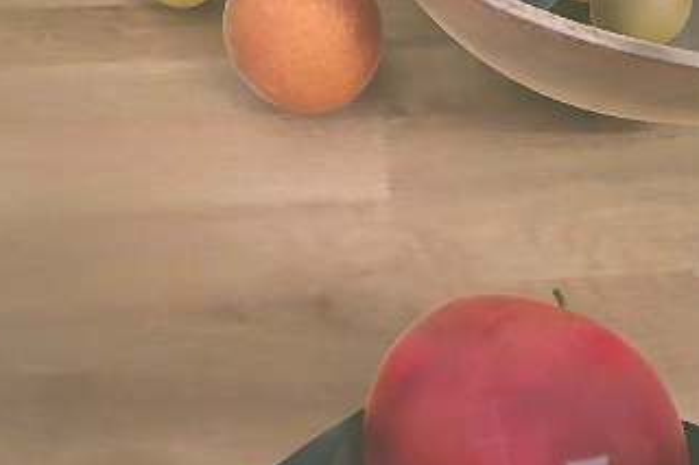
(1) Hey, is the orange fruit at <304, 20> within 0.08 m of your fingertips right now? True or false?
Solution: False.
